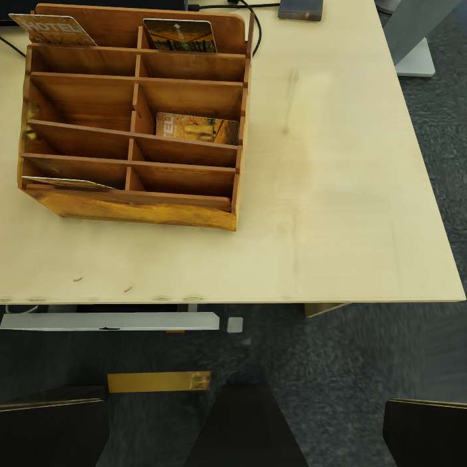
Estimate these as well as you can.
### What distance is pixel <45, 309> from the robot's fingertips (cm)? Tell me briefly.
Around 31.8 cm to pixel <45, 309>.

### The card at pixel <160, 29> - right of the hand or not? Write 1 for yes and 0 for no.
0

### With respect to the gripper, is pixel <373, 200> located on the left or on the right? Tell me briefly.
Right.

### Pixel <124, 103> closer than 70 cm to the fingertips? Write 1 for yes and 0 for no.
1

### Please tell me how far I should go up or down in the gripper's own frame to center on the card at pixel <160, 29>. In cm, please. Tell me briefly.
A correction of 17.2 cm up.

